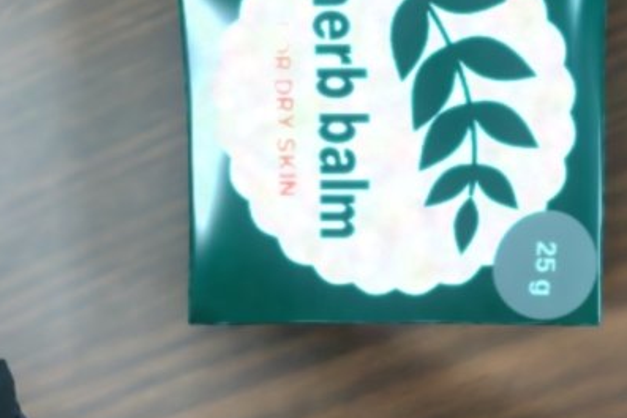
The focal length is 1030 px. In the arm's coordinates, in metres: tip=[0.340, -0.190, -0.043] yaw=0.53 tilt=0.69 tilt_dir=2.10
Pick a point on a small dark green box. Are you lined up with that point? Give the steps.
Small dark green box: at (479, 27)
Where the gripper would land, going straight down: (392, 314)
Error right in the picture ≈ 0.013 m
Error up in the picture ≈ 0.046 m
Picture right, in the arm's axes = (cos(yaw), sin(yaw)) = (cos(0.53), sin(0.53)) = (0.863, 0.506)
Picture up, in the arm's axes = (-sin(yaw), cos(yaw)) = (-0.506, 0.863)
Move = error right · picture right + error up · picture up = 0.013 · (0.863, 0.506) + 0.046 · (-0.506, 0.863) = (-0.012, 0.046) m
Goal = tip + move = (0.340, -0.190) + (-0.012, 0.046) = (0.328, -0.144) m
Length of the move = √((-0.012)² + 0.046²) = 0.048 m
Lined up (within 0.02 m)? 0.048 ≥ 0.02, so no
